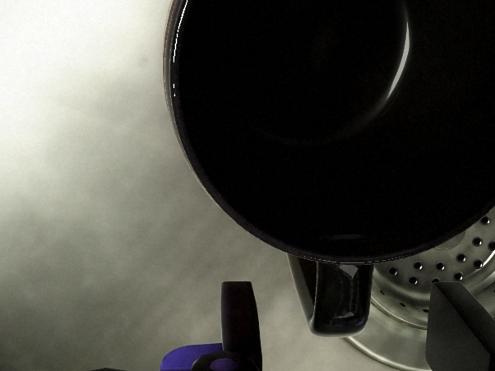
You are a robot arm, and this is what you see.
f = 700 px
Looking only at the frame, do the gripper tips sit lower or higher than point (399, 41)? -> The gripper tips are lower in the frame.
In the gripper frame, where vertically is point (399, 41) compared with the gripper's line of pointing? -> Point (399, 41) is 0.06 m up.
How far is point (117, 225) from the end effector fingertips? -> Around 0.12 m, I'd say.
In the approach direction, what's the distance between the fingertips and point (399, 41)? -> About 0.09 m.
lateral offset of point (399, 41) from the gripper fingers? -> Maybe 0.04 m right.
